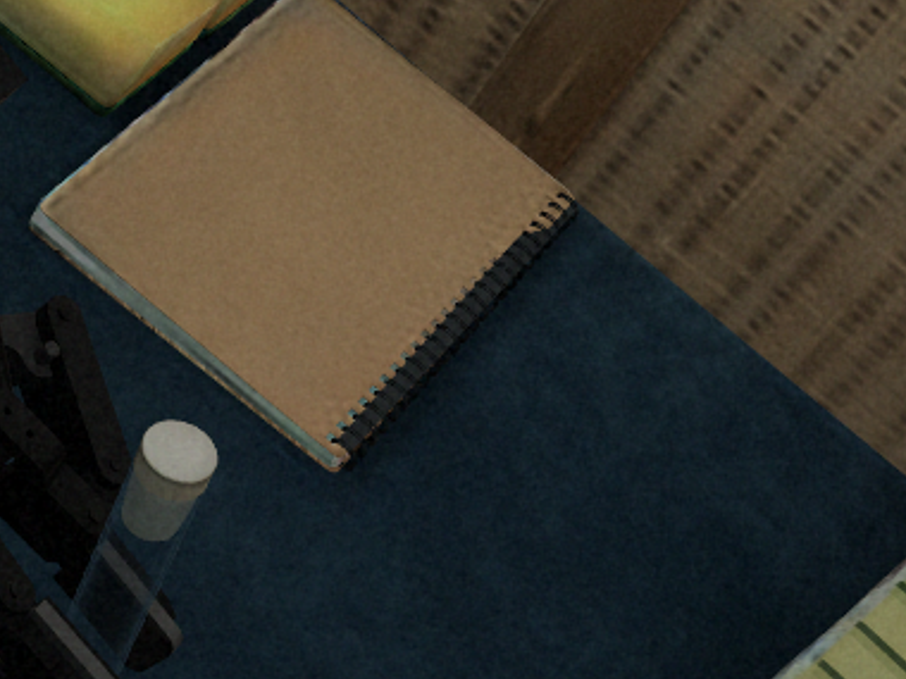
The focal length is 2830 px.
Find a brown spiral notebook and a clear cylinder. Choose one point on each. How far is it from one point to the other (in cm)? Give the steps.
Brown spiral notebook: at (253, 229), depth ≈ 110.6 cm
Clear cylinder: at (108, 618), depth ≈ 77.9 cm
Offset in the image plane ≈ 13.6 cm
Depth offset = 110.6 - 77.9 = 32.7 cm
Straight-line distance = sqrt(offset in the image plane^2 + depth offset^2) = sqrt(13.6^2 + 32.7^2) = 35.4 cm
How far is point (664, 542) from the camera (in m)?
1.12
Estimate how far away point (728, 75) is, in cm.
160.3
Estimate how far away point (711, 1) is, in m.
1.59
